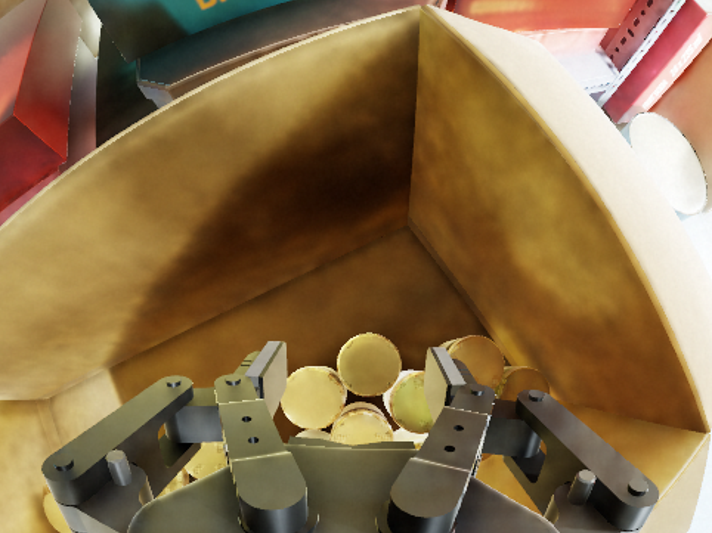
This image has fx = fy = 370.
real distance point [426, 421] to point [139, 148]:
10.4 inches.
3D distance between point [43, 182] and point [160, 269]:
5.9 inches.
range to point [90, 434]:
2.7 inches.
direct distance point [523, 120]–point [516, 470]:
5.5 inches.
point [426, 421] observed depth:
10.5 inches.
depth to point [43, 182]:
9.2 inches.
